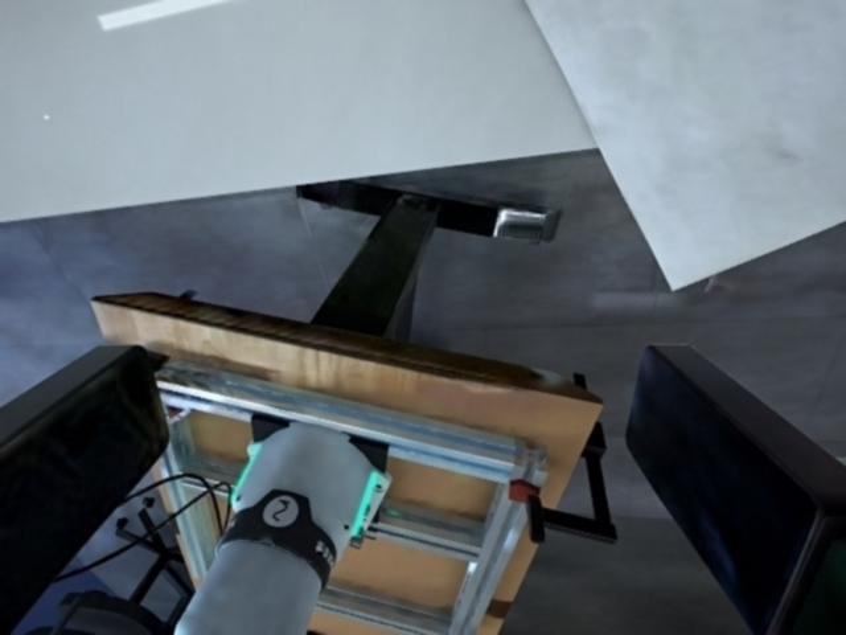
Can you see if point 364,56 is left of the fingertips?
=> Yes.
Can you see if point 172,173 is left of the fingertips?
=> Yes.
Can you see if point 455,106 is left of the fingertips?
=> No.
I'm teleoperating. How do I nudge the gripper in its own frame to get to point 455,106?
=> Right: 0.8 inches, up: 2.2 inches and forward: 6.4 inches.
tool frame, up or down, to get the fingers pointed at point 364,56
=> Up.
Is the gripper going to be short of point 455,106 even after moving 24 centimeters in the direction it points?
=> No.
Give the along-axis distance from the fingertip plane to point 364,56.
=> 6.5 inches.
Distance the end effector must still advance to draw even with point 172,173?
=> 7.9 inches.
